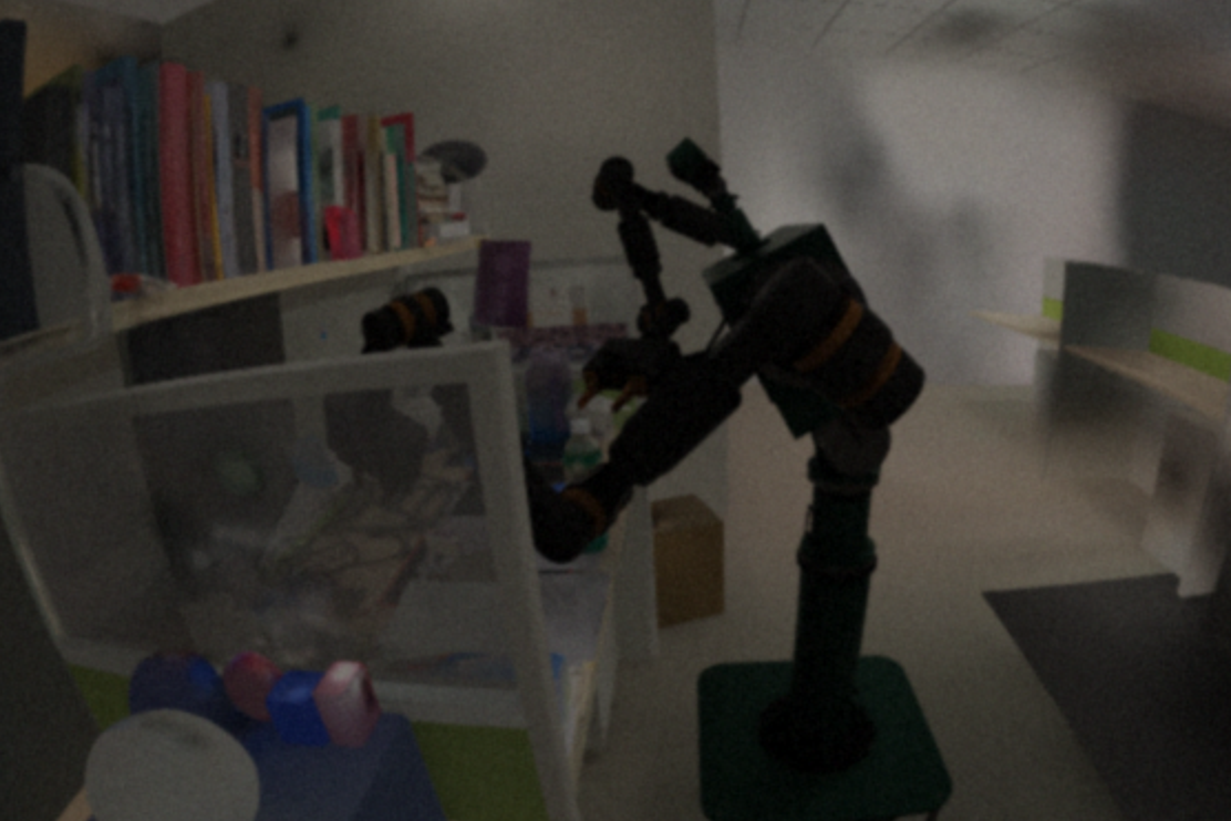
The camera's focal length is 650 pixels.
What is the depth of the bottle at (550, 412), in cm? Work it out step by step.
Real span ≈ 19.6 cm
Opposite edges: (547, 363), (552, 444)
Span in pixels = √((552 − 547)² + (444 − 363)²) = 81 px
Distance from the camera = focal length × real span ÷ span in pixels = 650 × 19.6 ÷ 81 = 157.3 cm
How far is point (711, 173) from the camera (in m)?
0.85
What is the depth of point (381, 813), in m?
0.40
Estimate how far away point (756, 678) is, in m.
1.45
